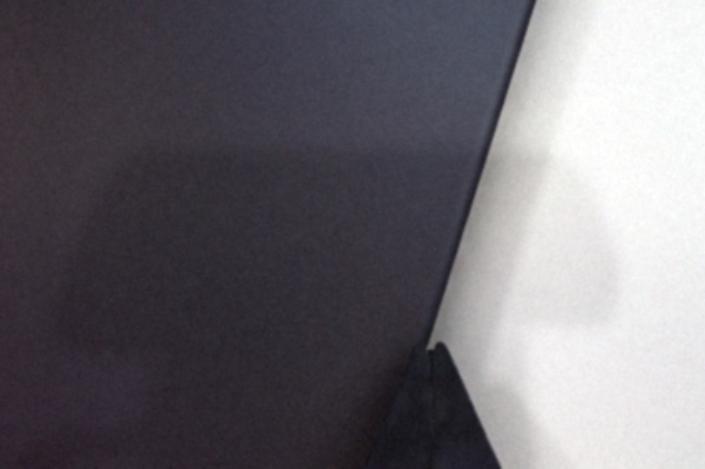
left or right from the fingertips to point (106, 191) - left
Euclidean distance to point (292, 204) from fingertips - 0.031 metres
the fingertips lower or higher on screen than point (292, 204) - lower
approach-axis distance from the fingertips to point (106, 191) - 0.018 metres
